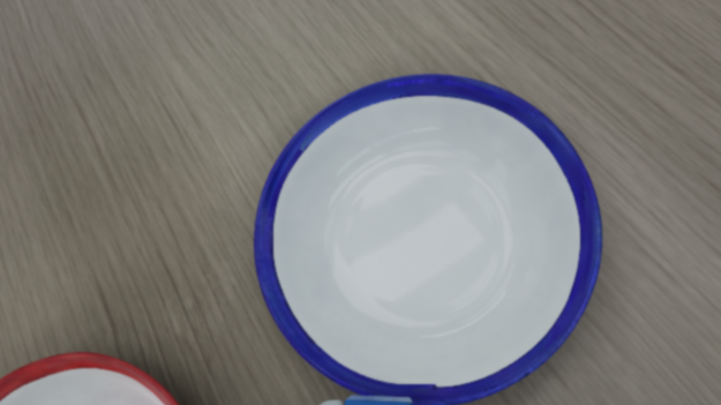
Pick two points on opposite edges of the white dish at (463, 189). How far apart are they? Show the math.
Real size ~ 14.1 cm
Edge pixels: (258, 201), (597, 277)
Size in pixels = sqrt((597 - 258)**2 + (277 - 201)**2) = 347 px
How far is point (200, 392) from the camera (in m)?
0.205
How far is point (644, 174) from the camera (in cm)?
20.0
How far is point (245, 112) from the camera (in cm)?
25.4
